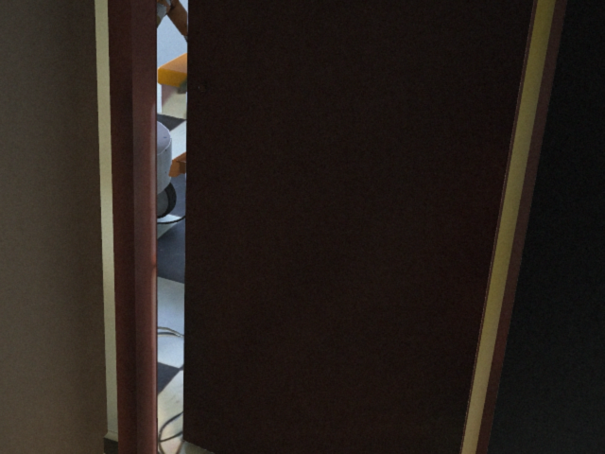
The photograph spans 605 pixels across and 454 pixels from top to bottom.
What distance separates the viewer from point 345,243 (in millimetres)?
2167

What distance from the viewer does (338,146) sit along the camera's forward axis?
2.084 metres

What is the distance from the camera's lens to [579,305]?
1852 mm

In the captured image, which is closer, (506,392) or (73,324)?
(506,392)

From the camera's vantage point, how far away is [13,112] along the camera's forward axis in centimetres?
192.2

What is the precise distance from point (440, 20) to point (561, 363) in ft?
2.183

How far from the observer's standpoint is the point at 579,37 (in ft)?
5.443

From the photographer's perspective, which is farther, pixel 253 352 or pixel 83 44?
pixel 253 352

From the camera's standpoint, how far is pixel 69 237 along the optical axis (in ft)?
7.248

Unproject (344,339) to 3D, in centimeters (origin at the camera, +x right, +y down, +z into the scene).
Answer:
(9.2, 24.4, 226.5)

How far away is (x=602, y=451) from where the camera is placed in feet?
6.417

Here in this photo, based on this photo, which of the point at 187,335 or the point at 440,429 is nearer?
the point at 440,429

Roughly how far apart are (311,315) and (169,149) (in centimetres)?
136.8

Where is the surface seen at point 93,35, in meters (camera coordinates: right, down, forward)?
(-0.426, -0.390, 2.116)

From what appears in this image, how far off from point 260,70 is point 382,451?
2.928 ft

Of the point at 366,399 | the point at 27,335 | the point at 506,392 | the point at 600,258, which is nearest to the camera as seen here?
the point at 600,258

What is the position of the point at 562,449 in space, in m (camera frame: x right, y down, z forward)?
(0.498, 0.426, 1.988)

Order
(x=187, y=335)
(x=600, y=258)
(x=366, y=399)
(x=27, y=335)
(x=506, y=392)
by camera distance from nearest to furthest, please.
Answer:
1. (x=600, y=258)
2. (x=506, y=392)
3. (x=27, y=335)
4. (x=366, y=399)
5. (x=187, y=335)

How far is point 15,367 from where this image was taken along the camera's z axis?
6.975ft

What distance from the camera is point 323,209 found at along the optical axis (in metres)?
2.162

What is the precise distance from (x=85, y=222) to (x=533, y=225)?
3.213 feet

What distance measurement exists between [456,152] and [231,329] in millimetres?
752

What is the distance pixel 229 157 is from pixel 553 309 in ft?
2.521
